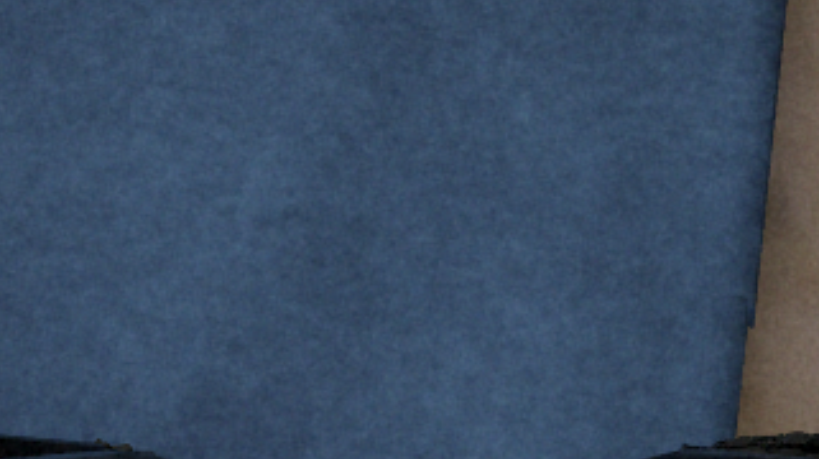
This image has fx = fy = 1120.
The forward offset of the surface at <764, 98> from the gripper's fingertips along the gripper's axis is 3.7 inches.
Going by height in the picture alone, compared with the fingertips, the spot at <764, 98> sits higher.
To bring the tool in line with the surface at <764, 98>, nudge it right.
